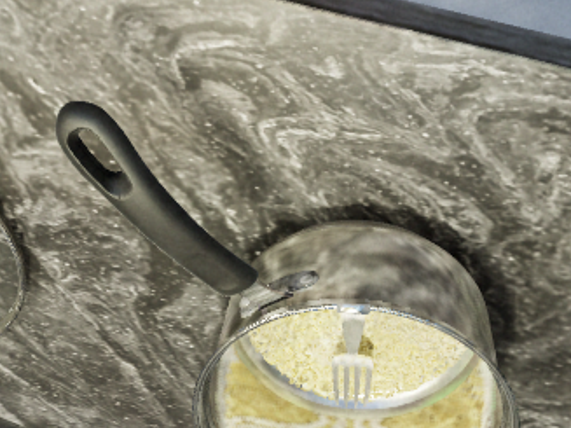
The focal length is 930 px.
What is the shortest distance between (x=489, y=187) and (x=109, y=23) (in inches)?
9.02

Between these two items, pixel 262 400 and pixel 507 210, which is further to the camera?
pixel 262 400

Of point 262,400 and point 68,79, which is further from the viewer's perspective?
point 262,400

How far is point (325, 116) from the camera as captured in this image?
0.518 metres

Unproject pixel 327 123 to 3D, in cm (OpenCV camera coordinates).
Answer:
(2.3, -5.0, 52.0)

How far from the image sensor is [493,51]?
48.9 cm

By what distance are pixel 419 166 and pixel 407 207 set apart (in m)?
0.028

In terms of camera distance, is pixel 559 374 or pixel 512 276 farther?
pixel 559 374

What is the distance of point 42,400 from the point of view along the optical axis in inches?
26.52

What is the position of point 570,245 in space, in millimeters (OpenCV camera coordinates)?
(163, 18, 553)

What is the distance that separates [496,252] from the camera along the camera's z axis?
56.1 cm

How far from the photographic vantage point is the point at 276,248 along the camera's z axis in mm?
540

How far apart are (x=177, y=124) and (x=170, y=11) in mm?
68

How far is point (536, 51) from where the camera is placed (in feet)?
1.637

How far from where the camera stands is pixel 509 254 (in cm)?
56.1

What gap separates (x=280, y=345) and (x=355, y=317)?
0.422 feet

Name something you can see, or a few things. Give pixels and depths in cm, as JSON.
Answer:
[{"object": "fork", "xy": [353, 318], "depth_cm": 49.1}]

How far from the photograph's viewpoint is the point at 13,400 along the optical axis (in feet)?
2.221
